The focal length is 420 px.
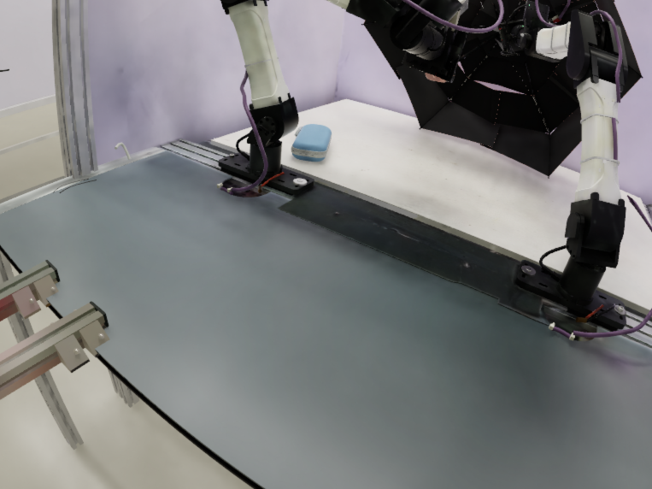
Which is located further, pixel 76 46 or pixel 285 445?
pixel 76 46

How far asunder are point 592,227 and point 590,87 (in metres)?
0.216

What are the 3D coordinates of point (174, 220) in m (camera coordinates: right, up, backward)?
(-0.244, 0.037, -0.651)

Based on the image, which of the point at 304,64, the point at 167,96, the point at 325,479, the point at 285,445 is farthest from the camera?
the point at 304,64

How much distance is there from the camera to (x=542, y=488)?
0.330m

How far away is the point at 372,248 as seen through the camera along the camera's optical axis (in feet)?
2.158

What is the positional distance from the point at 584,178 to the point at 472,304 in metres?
0.262

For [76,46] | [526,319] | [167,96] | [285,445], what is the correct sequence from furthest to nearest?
[167,96], [76,46], [526,319], [285,445]

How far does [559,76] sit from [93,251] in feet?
3.689

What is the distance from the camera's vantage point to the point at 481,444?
0.375m

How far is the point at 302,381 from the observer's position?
0.424m

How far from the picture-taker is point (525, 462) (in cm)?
35.7

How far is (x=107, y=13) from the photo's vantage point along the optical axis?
660 mm

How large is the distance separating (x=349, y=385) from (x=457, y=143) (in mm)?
983

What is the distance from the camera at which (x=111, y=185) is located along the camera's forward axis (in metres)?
0.724

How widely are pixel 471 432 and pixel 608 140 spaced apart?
461mm

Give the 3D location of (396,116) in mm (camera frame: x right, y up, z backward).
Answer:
(246, 432, -1384)

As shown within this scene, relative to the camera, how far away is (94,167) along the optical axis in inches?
30.04

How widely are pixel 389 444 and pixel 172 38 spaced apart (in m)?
0.893

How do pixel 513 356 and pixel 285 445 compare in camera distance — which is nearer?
pixel 285 445

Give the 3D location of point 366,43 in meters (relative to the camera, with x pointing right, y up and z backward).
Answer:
(0.153, 0.715, -1.388)

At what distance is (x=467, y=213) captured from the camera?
813 mm

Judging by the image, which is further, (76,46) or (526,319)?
(76,46)
